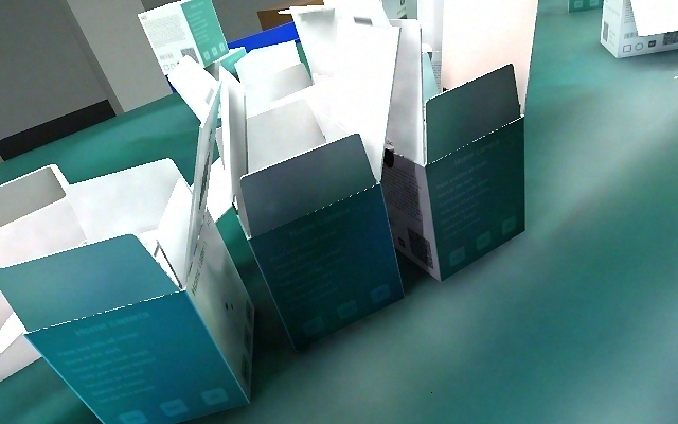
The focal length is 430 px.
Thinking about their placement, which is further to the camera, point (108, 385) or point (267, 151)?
point (267, 151)

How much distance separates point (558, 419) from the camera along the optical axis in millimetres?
221

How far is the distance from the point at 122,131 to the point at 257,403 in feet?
2.59

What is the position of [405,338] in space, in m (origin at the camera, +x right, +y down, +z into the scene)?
(0.044, 0.084, 0.286)

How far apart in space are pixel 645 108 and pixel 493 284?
12.47 inches

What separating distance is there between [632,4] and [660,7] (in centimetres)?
3.0

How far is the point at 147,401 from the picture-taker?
260mm

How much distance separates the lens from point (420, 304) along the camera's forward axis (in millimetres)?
308

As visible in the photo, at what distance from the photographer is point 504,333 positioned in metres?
0.27

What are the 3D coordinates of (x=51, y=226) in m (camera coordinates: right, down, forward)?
(-0.221, 0.011, 0.334)

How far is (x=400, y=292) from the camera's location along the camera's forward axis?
0.31m

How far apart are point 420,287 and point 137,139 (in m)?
0.69

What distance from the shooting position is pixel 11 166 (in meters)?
0.87

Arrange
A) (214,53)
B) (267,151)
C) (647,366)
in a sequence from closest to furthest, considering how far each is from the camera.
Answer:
(647,366) → (267,151) → (214,53)

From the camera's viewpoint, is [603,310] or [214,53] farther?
[214,53]

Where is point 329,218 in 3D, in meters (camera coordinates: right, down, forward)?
(-0.005, 0.004, 0.263)

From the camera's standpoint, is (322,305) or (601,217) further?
(601,217)

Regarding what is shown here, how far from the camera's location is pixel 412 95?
260mm

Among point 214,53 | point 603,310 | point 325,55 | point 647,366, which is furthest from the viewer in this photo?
point 214,53

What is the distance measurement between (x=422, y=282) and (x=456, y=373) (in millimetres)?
82

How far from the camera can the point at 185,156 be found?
2.232 ft

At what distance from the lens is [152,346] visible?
0.24 m

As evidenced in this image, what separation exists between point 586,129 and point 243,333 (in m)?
0.40
